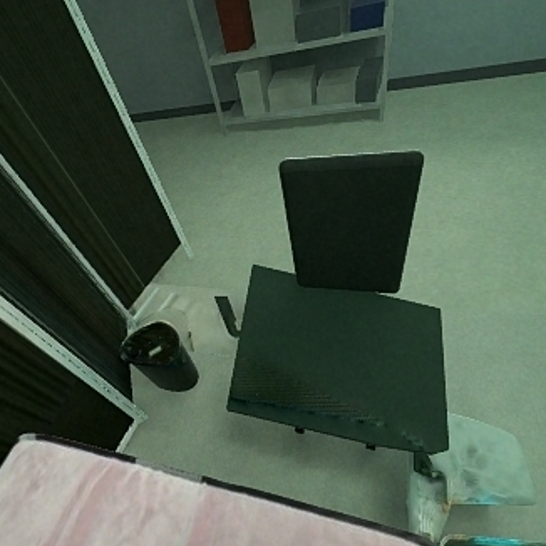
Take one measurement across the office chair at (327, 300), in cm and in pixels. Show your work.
True span ≈ 63.5 cm
Edges: (318, 156), (336, 436)
Span in pixels = √((336 − 318)² + (436 − 156)²) = 281 px
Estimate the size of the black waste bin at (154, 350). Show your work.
True span ≈ 33.6 cm
Edges: (134, 330), (197, 381)
Span in pixels = √((197 − 134)² + (381 − 330)²) = 81 px
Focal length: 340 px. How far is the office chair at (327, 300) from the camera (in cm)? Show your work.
Depth = focal length × true span / span in pixels = 340 × 63.5 / 281 = 76.8 cm
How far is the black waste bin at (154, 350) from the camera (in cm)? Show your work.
Depth = focal length × true span / span in pixels = 340 × 33.6 / 81 = 141.0 cm
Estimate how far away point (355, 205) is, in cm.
78.5
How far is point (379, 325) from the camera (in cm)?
92.8
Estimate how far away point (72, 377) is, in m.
1.057
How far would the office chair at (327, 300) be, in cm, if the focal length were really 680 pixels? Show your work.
Depth = focal length × true span / span in pixels = 680 × 63.5 / 281 = 153.7 cm
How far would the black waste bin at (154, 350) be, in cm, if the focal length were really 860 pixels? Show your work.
Depth = focal length × true span / span in pixels = 860 × 33.6 / 81 = 356.7 cm
